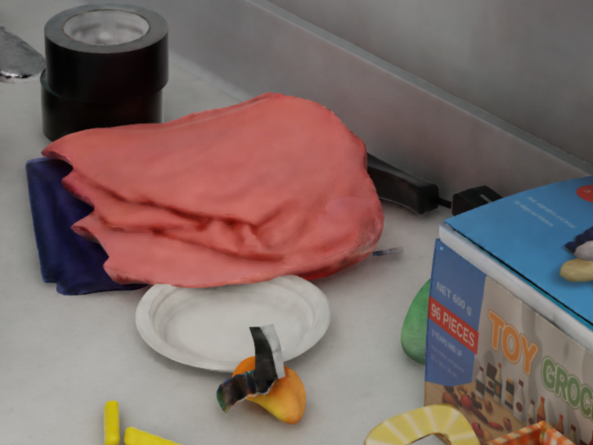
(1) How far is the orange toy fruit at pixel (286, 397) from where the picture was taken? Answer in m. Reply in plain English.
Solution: Judging by eye, the orange toy fruit at pixel (286, 397) is 1.59 metres from the camera.
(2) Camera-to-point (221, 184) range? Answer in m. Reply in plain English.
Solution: The range from the camera to point (221, 184) is 1.80 metres.
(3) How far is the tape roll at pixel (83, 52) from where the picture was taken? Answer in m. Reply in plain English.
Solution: Seen from the camera, the tape roll at pixel (83, 52) lies at a depth of 1.93 metres.
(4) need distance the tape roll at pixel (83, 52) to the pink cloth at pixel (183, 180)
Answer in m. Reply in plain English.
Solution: The distance separating the tape roll at pixel (83, 52) and the pink cloth at pixel (183, 180) is roughly 0.19 metres.
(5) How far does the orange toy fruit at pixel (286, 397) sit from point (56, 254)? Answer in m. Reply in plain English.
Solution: The distance from point (56, 254) to the orange toy fruit at pixel (286, 397) is 0.30 metres.
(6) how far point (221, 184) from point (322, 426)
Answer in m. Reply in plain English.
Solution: Point (221, 184) and point (322, 426) sit about 0.28 metres from each other.
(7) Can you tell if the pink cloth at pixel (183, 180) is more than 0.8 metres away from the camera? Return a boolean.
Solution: true
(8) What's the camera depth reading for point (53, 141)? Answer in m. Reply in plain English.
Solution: Point (53, 141) is at a depth of 1.99 metres.
